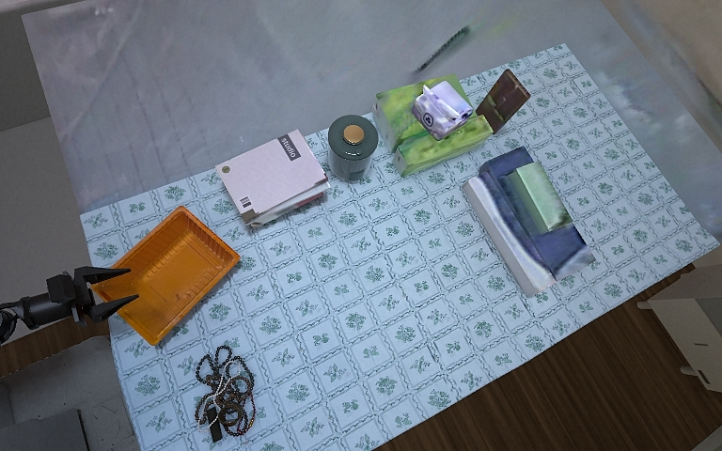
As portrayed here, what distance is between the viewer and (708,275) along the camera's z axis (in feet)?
4.287

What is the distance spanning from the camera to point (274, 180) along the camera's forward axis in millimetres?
818

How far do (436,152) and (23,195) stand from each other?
1602 millimetres

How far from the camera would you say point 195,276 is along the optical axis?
0.827 m

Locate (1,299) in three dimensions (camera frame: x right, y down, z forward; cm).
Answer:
(-131.2, 26.9, 117.2)

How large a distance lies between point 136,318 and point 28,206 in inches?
39.55

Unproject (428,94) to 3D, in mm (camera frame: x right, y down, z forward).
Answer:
(181, -353, 865)

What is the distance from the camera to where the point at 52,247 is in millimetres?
1238

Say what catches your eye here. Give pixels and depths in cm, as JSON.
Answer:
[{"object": "long blue box", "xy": [560, 241], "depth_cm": 89.2}, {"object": "pink book", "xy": [266, 167], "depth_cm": 82.5}, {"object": "long white box", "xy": [513, 250], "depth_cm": 87.2}, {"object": "pale purple package", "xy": [437, 117], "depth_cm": 85.6}, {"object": "light green box", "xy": [543, 192], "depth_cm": 88.4}]

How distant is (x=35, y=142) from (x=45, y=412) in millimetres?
1092

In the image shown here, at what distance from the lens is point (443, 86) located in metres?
0.888

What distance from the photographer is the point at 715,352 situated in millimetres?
1203

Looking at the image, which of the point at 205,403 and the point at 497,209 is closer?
the point at 205,403

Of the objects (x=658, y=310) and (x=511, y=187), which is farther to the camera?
(x=658, y=310)

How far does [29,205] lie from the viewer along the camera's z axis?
1272 millimetres

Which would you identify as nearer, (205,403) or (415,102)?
(205,403)

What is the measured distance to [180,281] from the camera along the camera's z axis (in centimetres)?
82.0

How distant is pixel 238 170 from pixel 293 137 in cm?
16.8
